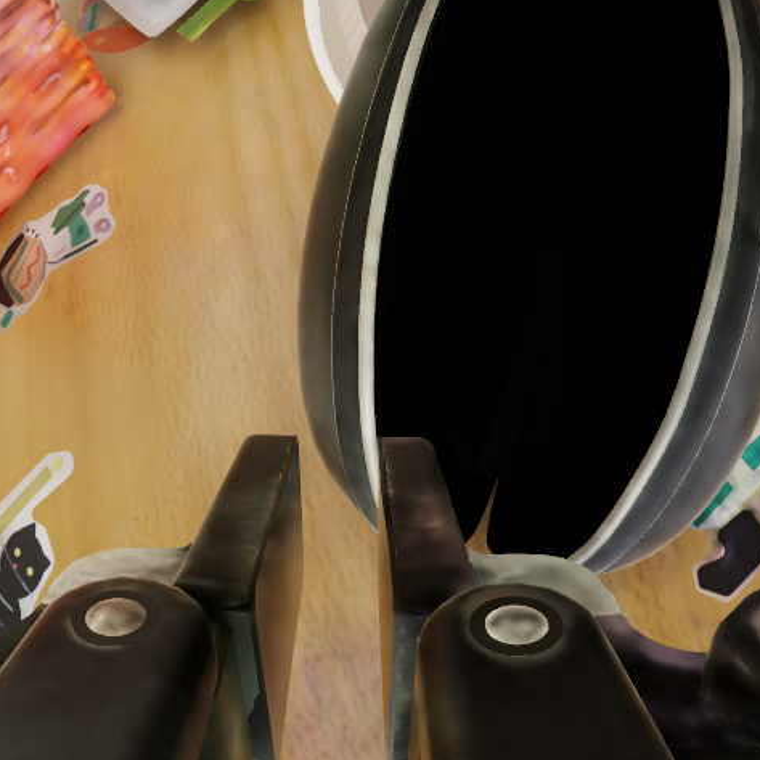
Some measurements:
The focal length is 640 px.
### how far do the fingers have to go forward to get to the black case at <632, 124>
5.8 centimetres

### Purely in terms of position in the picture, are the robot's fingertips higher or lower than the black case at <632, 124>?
Lower

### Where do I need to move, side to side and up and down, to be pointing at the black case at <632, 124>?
Right 6.4 centimetres; up 5.9 centimetres

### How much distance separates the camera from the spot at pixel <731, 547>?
12.1 centimetres

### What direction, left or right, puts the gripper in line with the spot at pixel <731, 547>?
Right

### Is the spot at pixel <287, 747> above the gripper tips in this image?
No

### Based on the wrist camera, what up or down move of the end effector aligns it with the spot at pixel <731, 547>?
Down 3.5 centimetres

